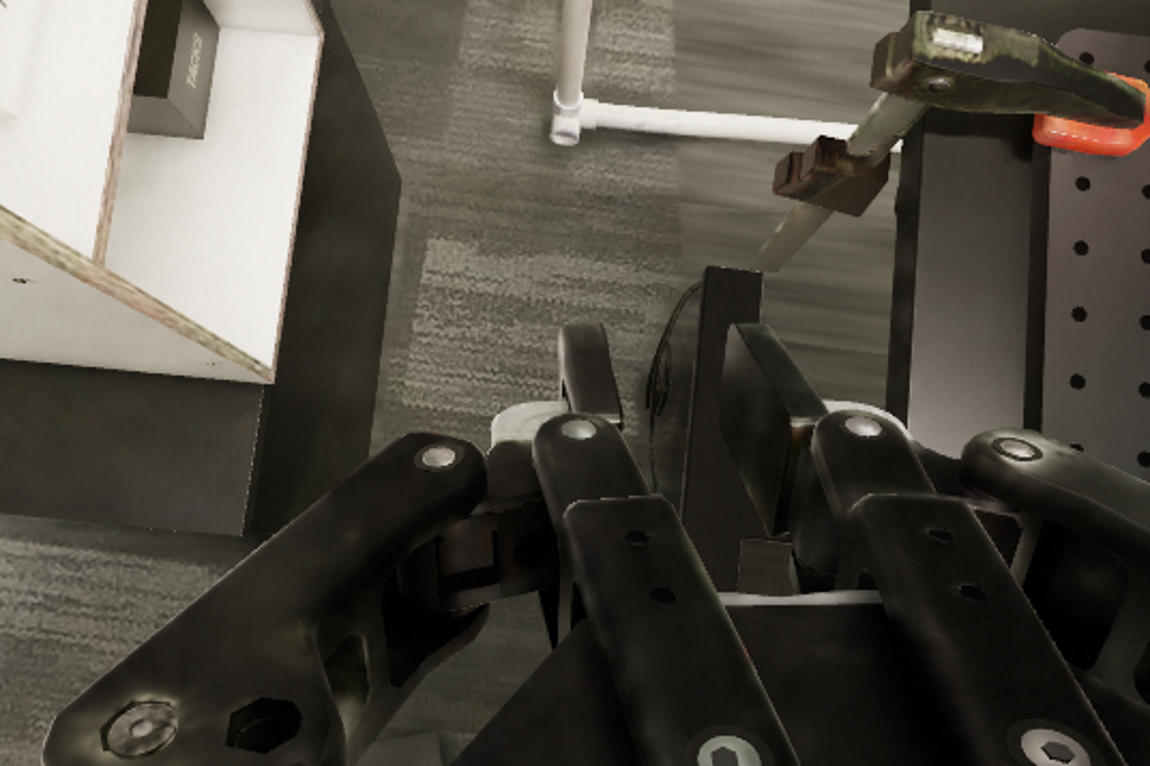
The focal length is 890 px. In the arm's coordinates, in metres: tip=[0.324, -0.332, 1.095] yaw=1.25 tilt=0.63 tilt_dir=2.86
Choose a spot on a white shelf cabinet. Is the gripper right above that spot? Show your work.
White shelf cabinet: at (52, 247)
Spot straight below the gripper: (546, 502)
Gap right in the picture ≈ -0.233 m
Gap up in the picture ≈ 0.095 m
Picture right, in the arm's axes = (cos(yaw), sin(yaw)) = (cos(1.25), sin(1.25)) = (0.315, 0.949)
Picture up, in the arm's axes = (-sin(yaw), cos(yaw)) = (-0.949, 0.315)
Move = gap right × picture right + gap up × picture up = -0.233 × (0.315, 0.949) + 0.095 × (-0.949, 0.315) = (-0.164, -0.191) m
Target = tip + move = (0.324, -0.332) + (-0.164, -0.191) = (0.160, -0.523) m
Distance to move = √((-0.164)² + (-0.191)²) = 0.252 m
Lined up (within 0.02 m)? 0.252 ≥ 0.02, so no
